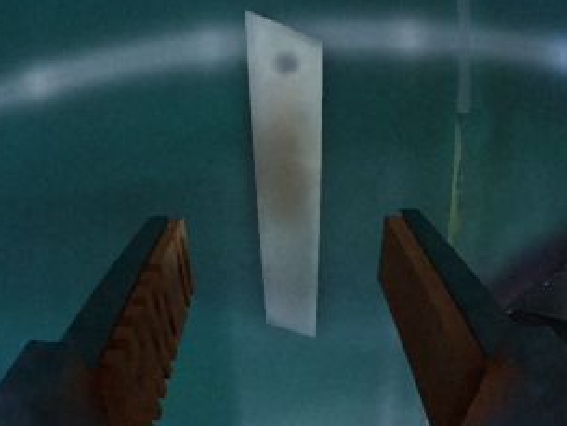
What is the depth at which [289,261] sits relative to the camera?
11.5cm

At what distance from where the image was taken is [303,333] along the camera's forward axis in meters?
0.127

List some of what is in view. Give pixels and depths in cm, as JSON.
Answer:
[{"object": "flat strip", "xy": [292, 292], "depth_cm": 12.0}]

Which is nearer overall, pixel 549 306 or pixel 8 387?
pixel 8 387

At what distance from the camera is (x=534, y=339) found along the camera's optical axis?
3.2 centimetres

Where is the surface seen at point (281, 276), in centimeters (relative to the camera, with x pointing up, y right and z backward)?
(-1.9, -0.1, -11.7)

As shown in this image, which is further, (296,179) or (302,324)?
(302,324)

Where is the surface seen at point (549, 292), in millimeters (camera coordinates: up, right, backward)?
(-28, 99, -120)

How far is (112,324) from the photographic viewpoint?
0.140 ft

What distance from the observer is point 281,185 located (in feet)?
0.345

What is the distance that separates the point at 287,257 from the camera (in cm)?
11.5

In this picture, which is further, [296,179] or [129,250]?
[296,179]

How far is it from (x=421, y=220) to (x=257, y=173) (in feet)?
0.164

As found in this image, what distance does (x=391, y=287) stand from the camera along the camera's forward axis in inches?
2.59

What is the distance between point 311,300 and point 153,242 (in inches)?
2.79

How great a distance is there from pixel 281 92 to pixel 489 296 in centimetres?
7.0

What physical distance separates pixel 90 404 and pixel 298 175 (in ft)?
0.262

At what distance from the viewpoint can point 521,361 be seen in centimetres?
3.0
